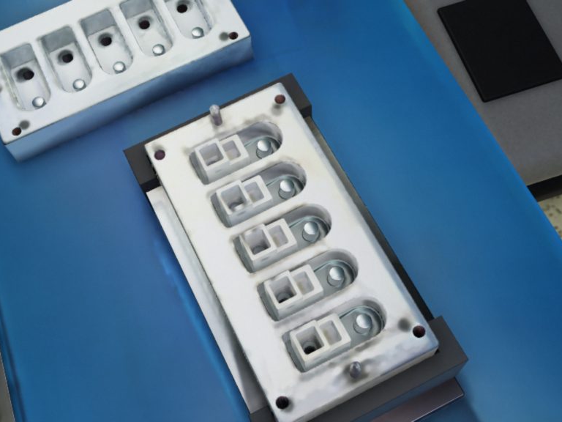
Ranking pixel (550, 267) and pixel (227, 303) by distance from the camera, which comes out farther? Format: JSON
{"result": "pixel (550, 267)"}
Along the viewing direction, how far away is pixel (86, 174)? Measure in centimeters. Format: JSON
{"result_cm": 44.4}
the camera and pixel (194, 45) more than 79 centimetres apart? Format: JSON
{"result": false}
